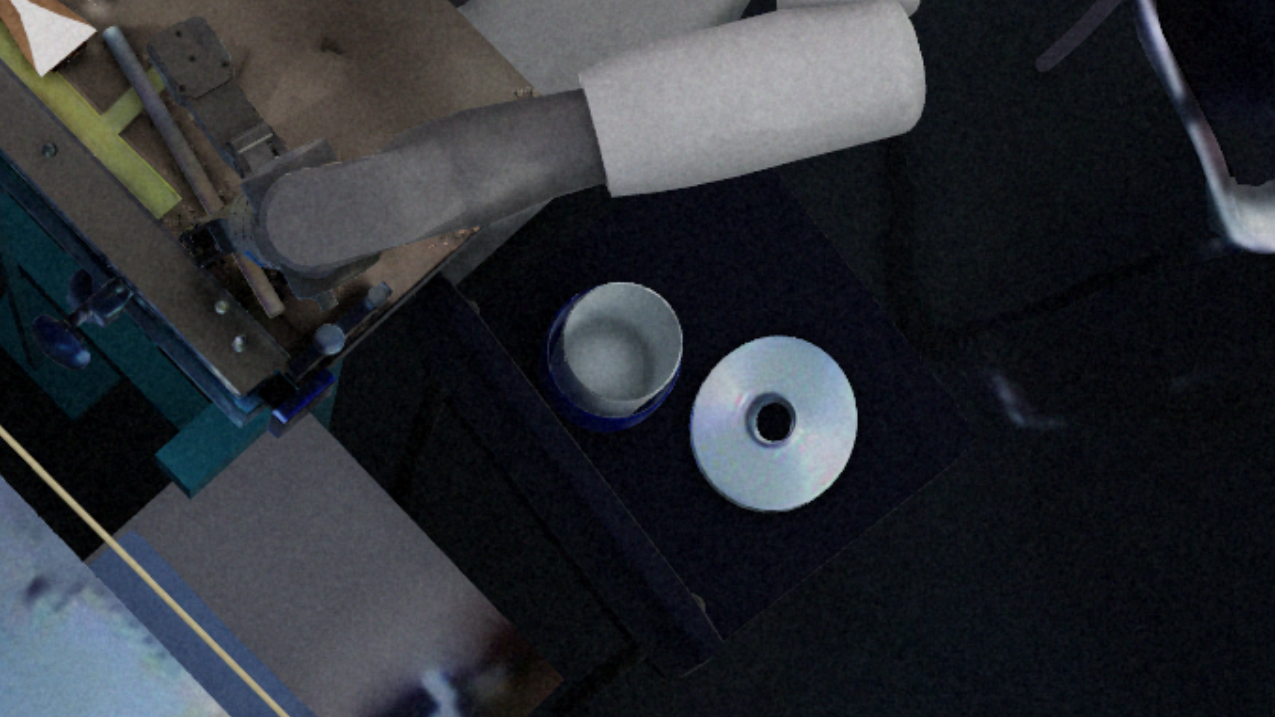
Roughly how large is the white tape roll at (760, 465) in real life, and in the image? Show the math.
Real size ≈ 15.7 cm
Edge pixels: (711, 487), (835, 363)
Size in pixels = √((835 - 711)² + (487 - 363)²) = 175 px
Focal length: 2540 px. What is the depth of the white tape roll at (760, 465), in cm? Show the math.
Distance = focal length × real size / size in pixels = 2540 × 15.7 / 175 = 227.9 cm
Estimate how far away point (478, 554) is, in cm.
262.3
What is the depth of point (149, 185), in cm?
176.9
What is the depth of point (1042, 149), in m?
2.826
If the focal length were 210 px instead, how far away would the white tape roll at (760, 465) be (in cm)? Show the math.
Distance = focal length × real size / size in pixels = 210 × 15.7 / 175 = 18.8 cm
